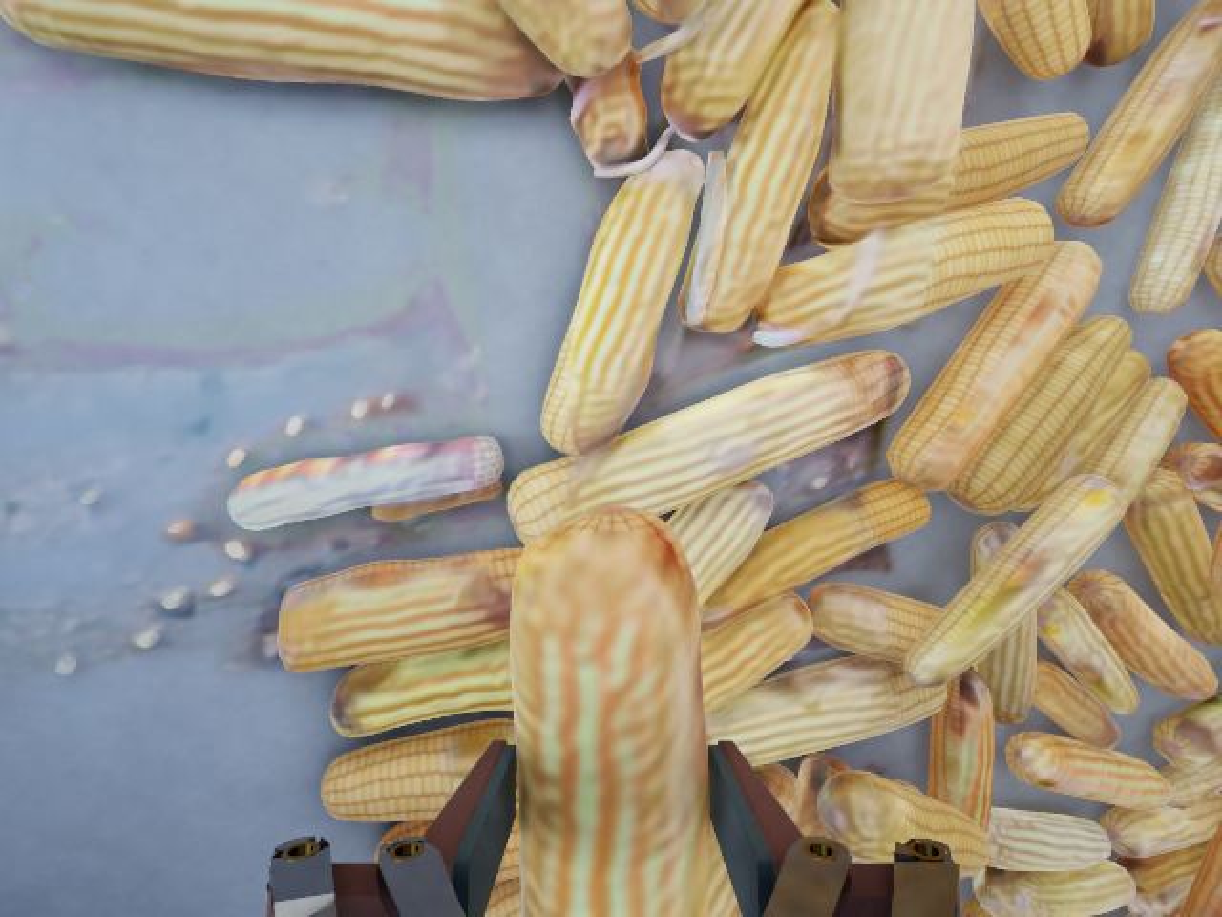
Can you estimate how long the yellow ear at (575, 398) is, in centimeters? around 15.0 centimeters
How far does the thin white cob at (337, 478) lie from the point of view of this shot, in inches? around 11.2 inches
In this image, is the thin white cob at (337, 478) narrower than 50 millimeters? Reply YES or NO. YES
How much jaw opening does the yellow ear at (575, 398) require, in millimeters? around 40 millimeters
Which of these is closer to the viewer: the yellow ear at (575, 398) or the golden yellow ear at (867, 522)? the yellow ear
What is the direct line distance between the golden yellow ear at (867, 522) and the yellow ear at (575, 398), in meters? around 0.204 meters
